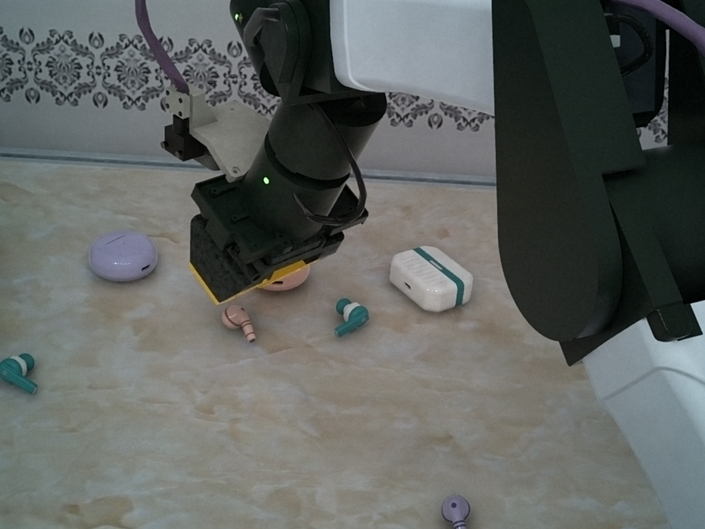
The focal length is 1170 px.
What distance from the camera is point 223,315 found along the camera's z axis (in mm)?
829

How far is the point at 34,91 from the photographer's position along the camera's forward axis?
1.041 metres

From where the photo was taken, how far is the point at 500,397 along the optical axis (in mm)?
790

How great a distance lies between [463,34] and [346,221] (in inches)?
8.95

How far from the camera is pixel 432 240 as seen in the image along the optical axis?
960 millimetres

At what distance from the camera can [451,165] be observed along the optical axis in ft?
3.529

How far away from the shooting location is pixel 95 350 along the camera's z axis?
0.805m

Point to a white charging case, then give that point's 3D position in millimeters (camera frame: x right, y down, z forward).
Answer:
(419, 280), at (50, 12, 868)

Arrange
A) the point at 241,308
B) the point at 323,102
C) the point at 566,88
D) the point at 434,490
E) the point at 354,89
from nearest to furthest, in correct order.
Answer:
the point at 566,88 < the point at 354,89 < the point at 323,102 < the point at 434,490 < the point at 241,308

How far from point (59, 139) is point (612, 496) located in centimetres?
60.7

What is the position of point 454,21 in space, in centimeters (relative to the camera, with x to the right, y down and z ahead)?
(4.3, -10.2, 49.1)

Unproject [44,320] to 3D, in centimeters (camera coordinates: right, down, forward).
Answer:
(-21.9, 4.0, 83.1)

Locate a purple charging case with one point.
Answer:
(130, 246)

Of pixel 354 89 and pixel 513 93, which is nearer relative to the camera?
pixel 513 93

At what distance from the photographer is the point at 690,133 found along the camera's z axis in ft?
1.490

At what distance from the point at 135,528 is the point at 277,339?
7.99 inches

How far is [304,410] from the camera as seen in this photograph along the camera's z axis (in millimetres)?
765

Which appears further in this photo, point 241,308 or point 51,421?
point 241,308

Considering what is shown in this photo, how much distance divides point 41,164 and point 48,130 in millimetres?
47
